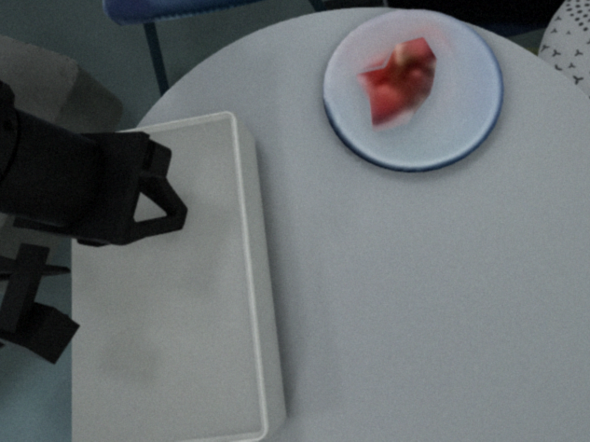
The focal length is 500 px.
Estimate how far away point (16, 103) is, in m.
1.003
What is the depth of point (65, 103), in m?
0.988
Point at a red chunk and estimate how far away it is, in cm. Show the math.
Location: (406, 91)
Edges: (364, 96), (435, 73)
Size in pixels = sqrt((435 - 364)^2 + (96 - 73)^2) = 75 px
Real size ≈ 6.5 cm
Distance = focal length * real size / size in pixels = 500 * 6.5 / 75 = 43.3 cm
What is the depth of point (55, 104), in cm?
98.9
